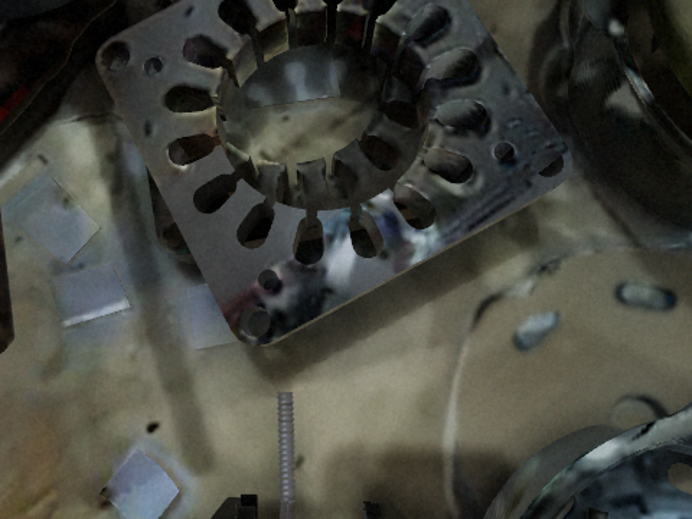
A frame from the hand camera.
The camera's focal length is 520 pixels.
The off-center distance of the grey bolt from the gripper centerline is 0.5cm left.
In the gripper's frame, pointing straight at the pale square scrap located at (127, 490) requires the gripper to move down.
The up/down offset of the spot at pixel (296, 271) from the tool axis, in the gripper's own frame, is 3.7cm up.
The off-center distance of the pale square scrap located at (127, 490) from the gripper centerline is 4.1cm left.
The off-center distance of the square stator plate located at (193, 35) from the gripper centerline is 2.6cm left.
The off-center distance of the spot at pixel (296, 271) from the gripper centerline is 0.3cm left.
